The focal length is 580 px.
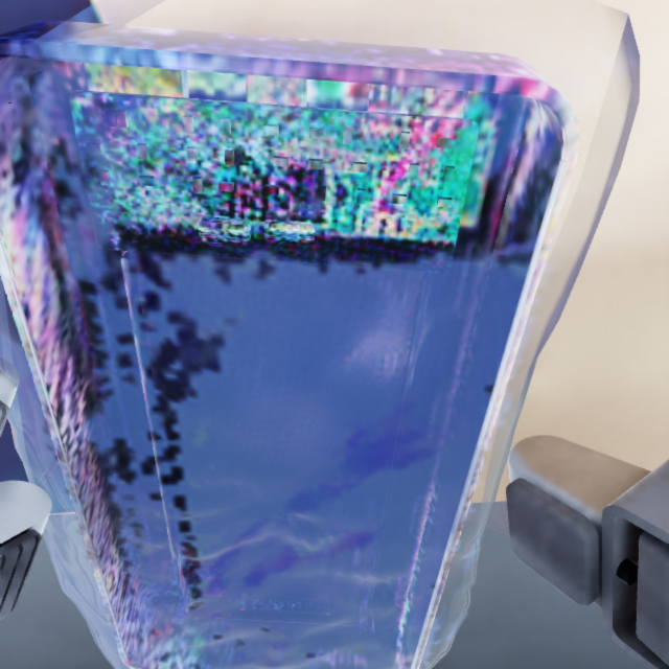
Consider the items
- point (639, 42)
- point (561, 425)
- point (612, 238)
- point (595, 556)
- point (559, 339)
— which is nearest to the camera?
point (595, 556)

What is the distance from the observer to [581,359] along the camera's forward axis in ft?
0.598

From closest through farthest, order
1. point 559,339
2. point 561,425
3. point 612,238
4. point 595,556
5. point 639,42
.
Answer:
point 595,556, point 639,42, point 612,238, point 559,339, point 561,425

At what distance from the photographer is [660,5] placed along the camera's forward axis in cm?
12.5

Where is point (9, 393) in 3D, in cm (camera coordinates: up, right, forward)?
(-1.0, -5.2, 9.4)

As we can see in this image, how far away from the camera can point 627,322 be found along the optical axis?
174 mm

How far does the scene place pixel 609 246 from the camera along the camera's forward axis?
0.159 meters

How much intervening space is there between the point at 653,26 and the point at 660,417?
12.5 cm

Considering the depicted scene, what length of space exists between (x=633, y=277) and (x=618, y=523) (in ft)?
0.309

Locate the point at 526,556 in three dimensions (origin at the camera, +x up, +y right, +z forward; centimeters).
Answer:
(-4.2, 3.7, 11.1)

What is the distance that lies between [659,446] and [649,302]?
0.065 metres

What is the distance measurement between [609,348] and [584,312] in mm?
18

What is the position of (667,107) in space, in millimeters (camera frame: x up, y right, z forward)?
(53, 78, 137)

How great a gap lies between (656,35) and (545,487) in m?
0.102

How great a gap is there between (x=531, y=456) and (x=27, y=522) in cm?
9.6

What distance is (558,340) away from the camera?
17.8 centimetres

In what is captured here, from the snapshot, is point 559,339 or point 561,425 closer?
point 559,339

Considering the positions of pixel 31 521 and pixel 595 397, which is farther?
pixel 595 397

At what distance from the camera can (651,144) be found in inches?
5.61

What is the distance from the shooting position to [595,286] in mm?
167

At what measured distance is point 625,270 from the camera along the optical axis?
0.163 meters

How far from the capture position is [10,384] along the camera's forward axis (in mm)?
95
